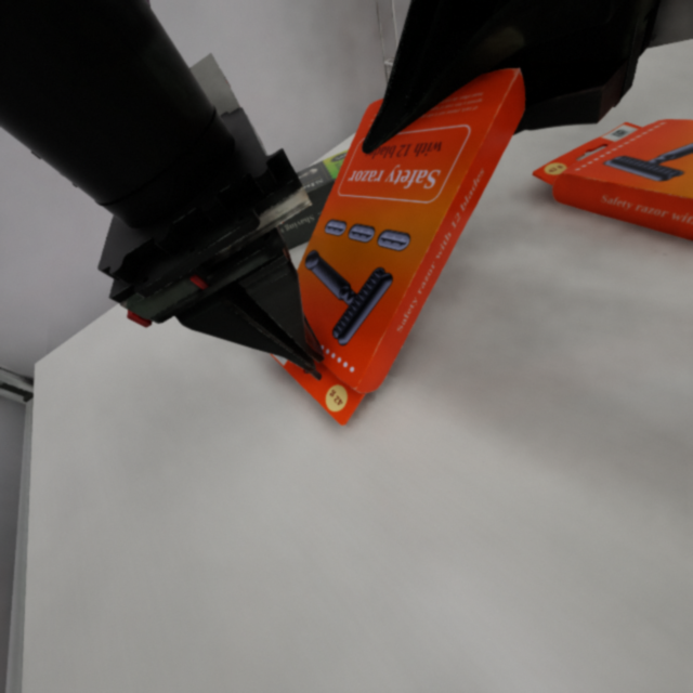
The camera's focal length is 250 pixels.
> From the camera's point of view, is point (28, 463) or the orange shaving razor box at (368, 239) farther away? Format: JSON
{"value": "point (28, 463)"}
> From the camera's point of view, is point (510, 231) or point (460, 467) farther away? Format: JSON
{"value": "point (510, 231)"}
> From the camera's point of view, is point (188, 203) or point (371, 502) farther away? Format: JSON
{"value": "point (371, 502)"}
